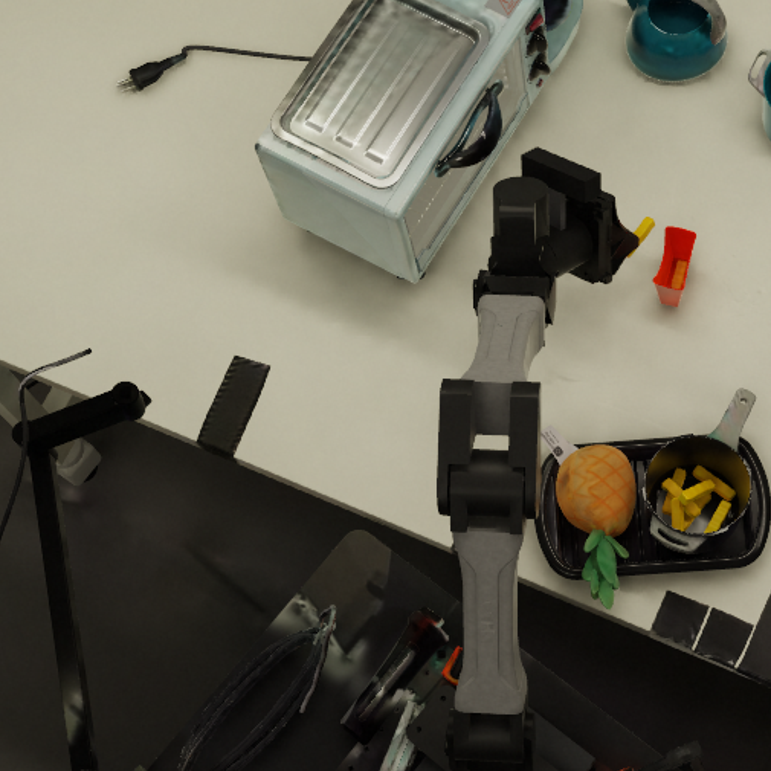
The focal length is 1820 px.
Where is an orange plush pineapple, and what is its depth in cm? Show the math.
Location: (587, 492)
Edges: (568, 520), (634, 502)
Apparent size = √((634 - 568)² + (520 - 502)²) = 68 px
Real size ≈ 7.4 cm
Depth = focal length · real size / apparent size = 1820 · 7.4 / 68 = 198.1 cm
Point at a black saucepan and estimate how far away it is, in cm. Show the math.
Location: (678, 455)
Edges: (646, 469), (751, 471)
Apparent size = √((751 - 646)² + (471 - 469)²) = 105 px
Real size ≈ 11.1 cm
Depth = focal length · real size / apparent size = 1820 · 11.1 / 105 = 192.4 cm
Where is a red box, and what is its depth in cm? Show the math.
Location: (680, 238)
Edges: (663, 303), (682, 227)
Apparent size = √((682 - 663)² + (303 - 227)²) = 78 px
Real size ≈ 9.0 cm
Depth = focal length · real size / apparent size = 1820 · 9.0 / 78 = 210.0 cm
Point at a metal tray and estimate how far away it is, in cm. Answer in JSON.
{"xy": [409, 52], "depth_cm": 200.2}
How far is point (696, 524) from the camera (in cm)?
199.2
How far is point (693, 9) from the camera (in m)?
2.240
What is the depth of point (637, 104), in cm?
219.7
